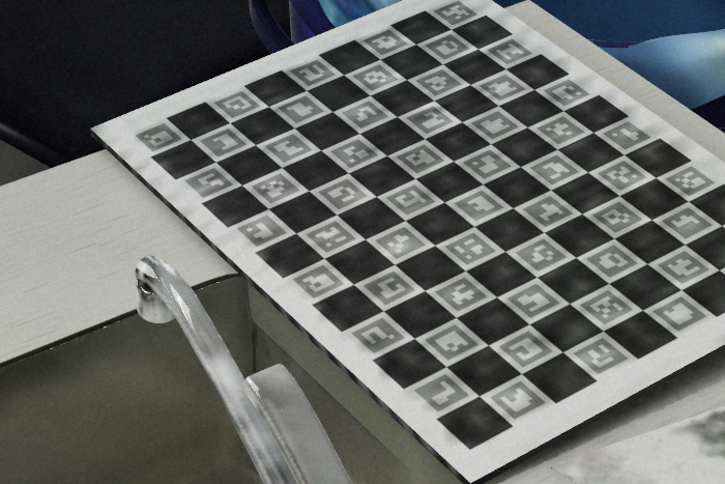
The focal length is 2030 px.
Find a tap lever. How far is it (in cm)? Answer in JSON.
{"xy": [294, 407], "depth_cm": 90.7}
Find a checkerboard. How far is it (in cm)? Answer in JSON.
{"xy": [464, 165], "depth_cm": 127.6}
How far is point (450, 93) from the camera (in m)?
1.332
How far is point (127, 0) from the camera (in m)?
2.228
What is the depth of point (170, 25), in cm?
219.3
